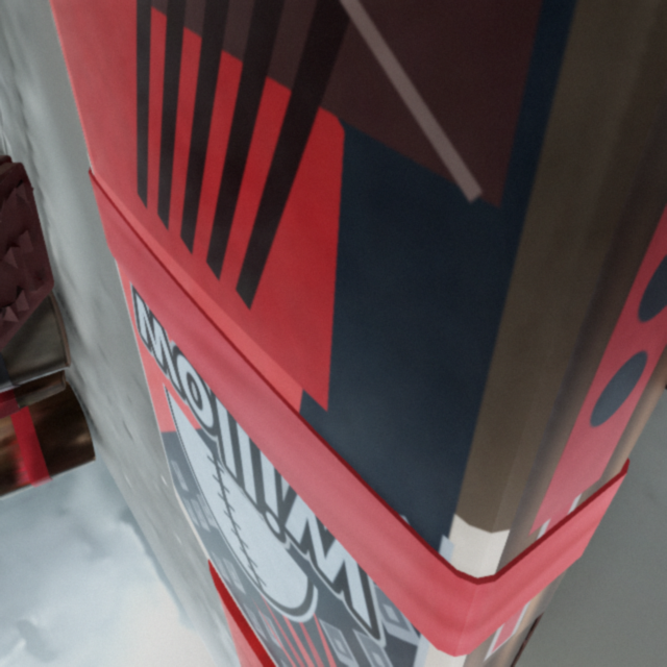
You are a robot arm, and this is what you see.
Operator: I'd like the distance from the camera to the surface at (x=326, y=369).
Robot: 7.4 centimetres
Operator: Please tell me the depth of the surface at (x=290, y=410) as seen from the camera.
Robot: 8.7 centimetres
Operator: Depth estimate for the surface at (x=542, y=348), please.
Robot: 4.8 centimetres
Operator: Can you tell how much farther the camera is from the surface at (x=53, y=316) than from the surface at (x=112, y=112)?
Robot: 45.5 centimetres
